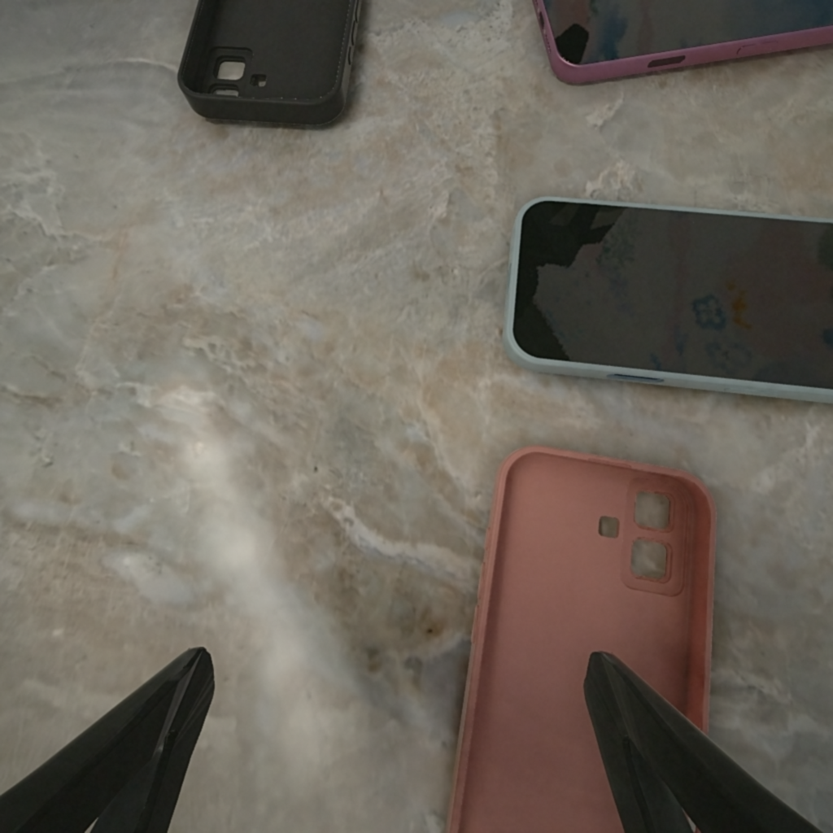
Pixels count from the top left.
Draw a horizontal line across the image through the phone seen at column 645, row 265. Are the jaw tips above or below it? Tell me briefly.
In the image, the jaw tips are below the phone seen at column 645, row 265.

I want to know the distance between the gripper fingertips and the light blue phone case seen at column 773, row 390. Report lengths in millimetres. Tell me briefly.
approx 160 mm

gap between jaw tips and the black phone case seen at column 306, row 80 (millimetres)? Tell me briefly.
Around 243 mm, I'd say.

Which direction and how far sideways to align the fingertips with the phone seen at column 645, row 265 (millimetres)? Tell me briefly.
96 mm right, more or less.

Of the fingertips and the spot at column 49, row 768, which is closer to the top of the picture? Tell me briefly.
The fingertips are closer to the top edge than the spot at column 49, row 768.

